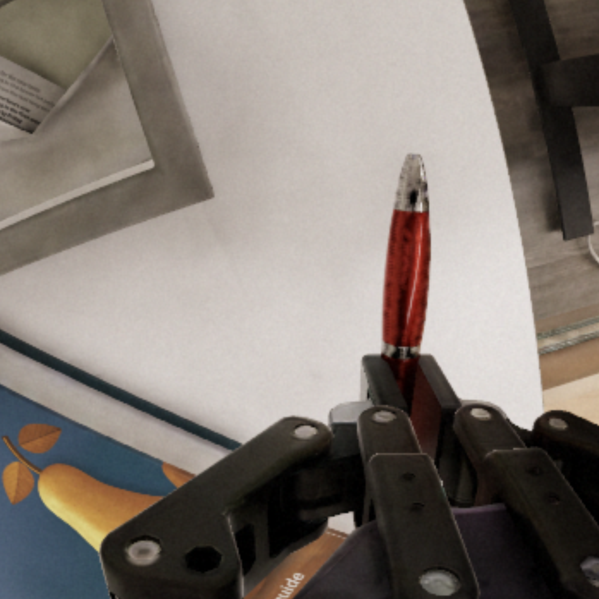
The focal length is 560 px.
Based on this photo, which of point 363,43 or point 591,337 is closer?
point 363,43

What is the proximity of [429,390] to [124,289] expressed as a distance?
143mm

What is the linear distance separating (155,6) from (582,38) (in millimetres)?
1093

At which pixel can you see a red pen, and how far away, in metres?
[402, 333], 0.153 metres

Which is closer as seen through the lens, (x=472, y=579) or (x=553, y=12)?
(x=472, y=579)

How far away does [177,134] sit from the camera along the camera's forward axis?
0.21 m

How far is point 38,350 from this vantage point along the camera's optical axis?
23.6 cm

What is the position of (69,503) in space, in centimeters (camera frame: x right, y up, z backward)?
(-9.9, -8.7, -21.4)

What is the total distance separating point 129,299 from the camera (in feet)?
0.76

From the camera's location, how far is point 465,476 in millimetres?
123

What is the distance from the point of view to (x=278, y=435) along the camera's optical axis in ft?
0.38

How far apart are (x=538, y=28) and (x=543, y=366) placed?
84.4 cm

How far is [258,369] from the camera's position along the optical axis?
0.793ft

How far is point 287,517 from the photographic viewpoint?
4.74 inches

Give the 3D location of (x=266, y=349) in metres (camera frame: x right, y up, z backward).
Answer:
(-0.014, -0.021, -0.239)

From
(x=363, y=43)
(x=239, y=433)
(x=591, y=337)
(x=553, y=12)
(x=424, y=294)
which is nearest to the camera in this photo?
(x=424, y=294)

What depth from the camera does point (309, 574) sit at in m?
0.23

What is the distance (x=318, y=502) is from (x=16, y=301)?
0.598ft
